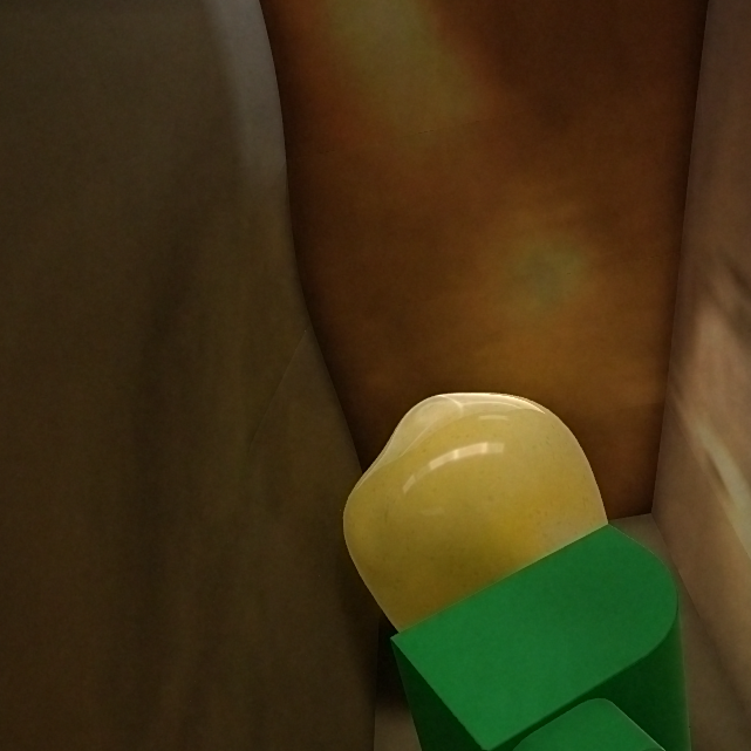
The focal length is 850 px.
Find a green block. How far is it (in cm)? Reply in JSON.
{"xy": [541, 689], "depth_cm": 15.7}
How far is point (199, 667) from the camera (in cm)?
13.6
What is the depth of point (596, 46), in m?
0.239
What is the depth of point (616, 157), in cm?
25.3
